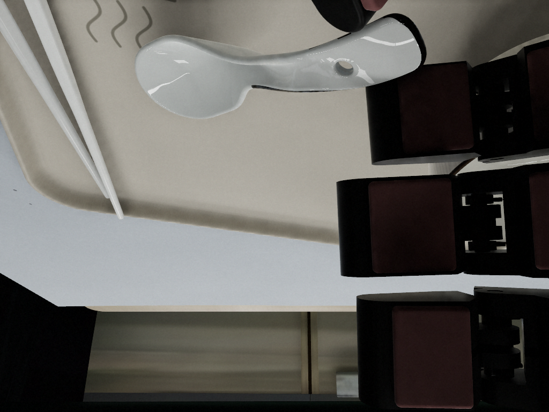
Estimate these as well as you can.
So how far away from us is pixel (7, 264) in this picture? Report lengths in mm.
469
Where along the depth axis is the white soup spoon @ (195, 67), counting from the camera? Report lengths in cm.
19
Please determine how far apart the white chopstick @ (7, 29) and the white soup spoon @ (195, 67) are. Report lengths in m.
0.08
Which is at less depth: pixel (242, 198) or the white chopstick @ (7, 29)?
white chopstick @ (7, 29)
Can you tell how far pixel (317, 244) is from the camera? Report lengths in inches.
16
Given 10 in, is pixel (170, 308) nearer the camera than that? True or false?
False
